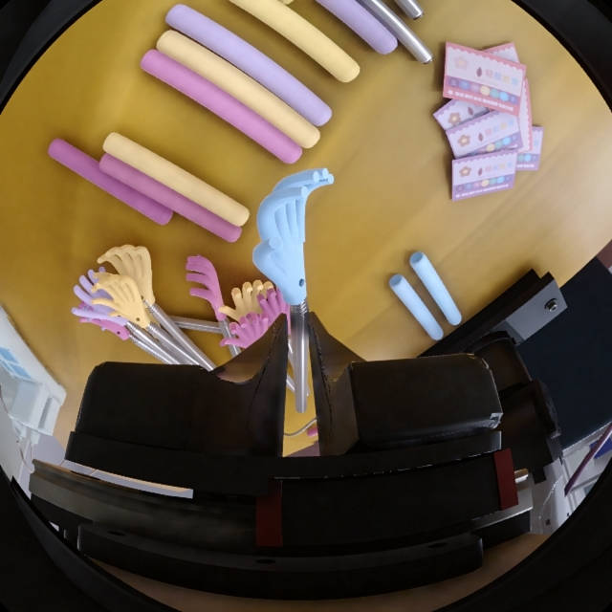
If the gripper were to line up with the lilac handle at 212,40, would it shift left or right?
A) left
B) right
=> A)
Quick check: the pink-headed rod at 251,333 or the card at 476,87, which is closer to the claw?
A) the pink-headed rod
B) the card
=> A)
How far apart are the fingertips and the yellow handle at 172,41?
A) 251 mm
B) 414 mm
C) 92 mm
D) 152 mm
=> D)
How far ahead of the fingertips, along the approach axis, is the lilac handle at 212,40?
A) 37 mm
B) 73 mm
=> B)
I'm aiming for the surface at 324,120: left or right from here?
A) left
B) right
=> B)
How far must I push the gripper forward so the fingertips line up with the surface at 324,120?
A) 145 mm
B) 33 mm
C) 70 mm
D) 301 mm
=> C)
